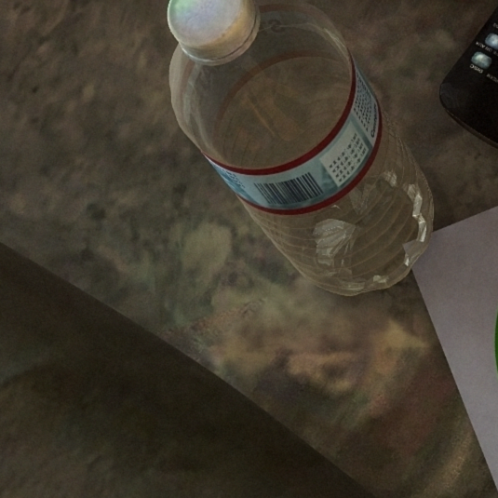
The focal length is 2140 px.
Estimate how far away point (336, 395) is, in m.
0.853
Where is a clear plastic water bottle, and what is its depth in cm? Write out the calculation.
Position in the image: (370, 218)
Endpoints: (235, 193), (383, 107)
Size in pixels = sqrt((383 - 235)**2 + (193 - 107)**2) = 171 px
Physical size ~ 6.2 cm
Distance = focal length * physical size / size in pixels = 2140 * 6.2 / 171 = 77.6 cm
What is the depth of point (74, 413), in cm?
73.4
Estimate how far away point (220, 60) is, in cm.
69.4
